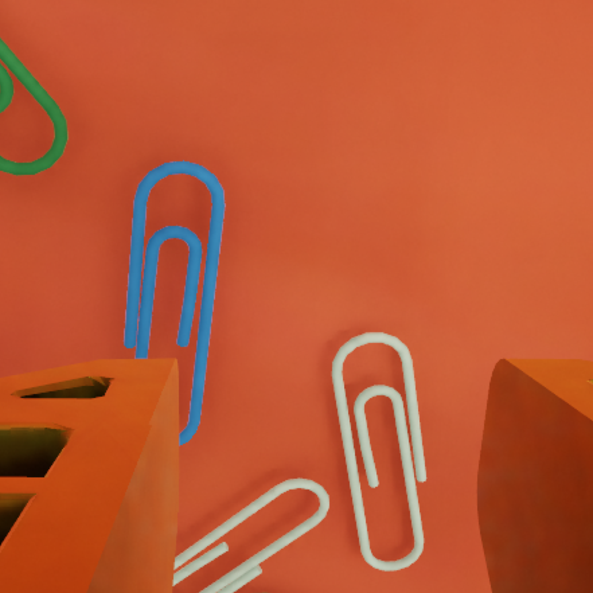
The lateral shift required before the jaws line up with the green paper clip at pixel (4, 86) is 3 cm left.
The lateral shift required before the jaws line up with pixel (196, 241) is 1 cm left.
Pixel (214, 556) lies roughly 6 cm from the fingertips.
